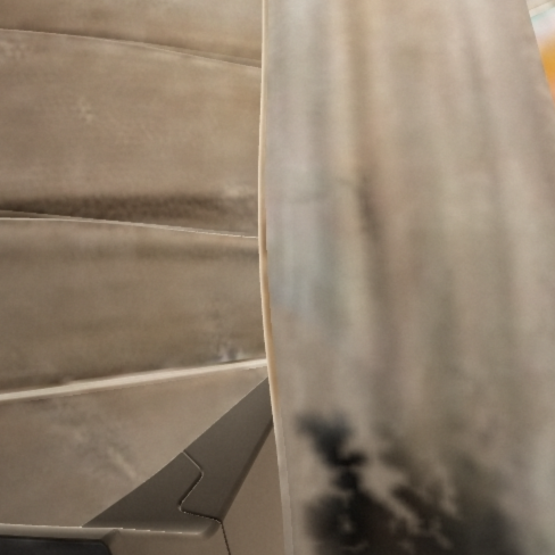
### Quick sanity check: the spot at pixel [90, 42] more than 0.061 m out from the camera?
Yes

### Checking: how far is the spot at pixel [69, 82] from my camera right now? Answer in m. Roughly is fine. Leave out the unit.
0.14

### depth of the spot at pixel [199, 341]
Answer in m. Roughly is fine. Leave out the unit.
0.17

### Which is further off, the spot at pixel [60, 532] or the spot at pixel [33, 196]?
spot at pixel [33, 196]

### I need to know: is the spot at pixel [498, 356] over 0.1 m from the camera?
No

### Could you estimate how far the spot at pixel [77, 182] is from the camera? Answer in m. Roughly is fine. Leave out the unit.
0.14

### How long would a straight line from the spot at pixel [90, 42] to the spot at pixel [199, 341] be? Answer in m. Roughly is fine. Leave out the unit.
0.09

